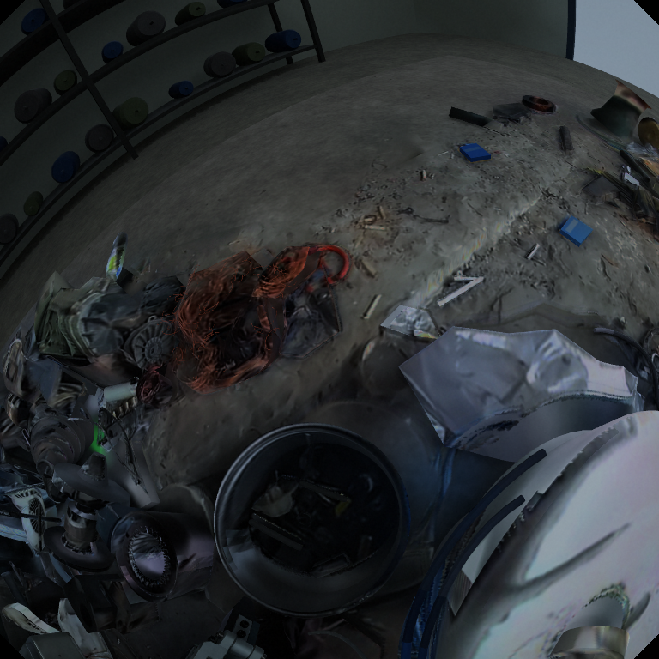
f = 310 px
Checking: how far is the rotor assembly at [75, 536] from my camera right now?
Options: 350 millimeters | 248 millimeters
248 millimeters
What's the z-distance of the steel pot at [244, 550] from the camera?
Options: 243 millimeters | 69 millimeters | 129 millimeters | 37 millimeters
243 millimeters
Find out if the dark motor stator at [152, 551] is farther than 130 millimeters from the camera
Options: Yes | No
Yes
What's the distance from my viewpoint to the spot at pixel [611, 396]?
Options: 207 millimeters | 117 millimeters
207 millimeters
i need the depth for the green casing at [104, 327]
Options: 372 millimeters | 740 millimeters | 94 millimeters | 187 millimeters
372 millimeters
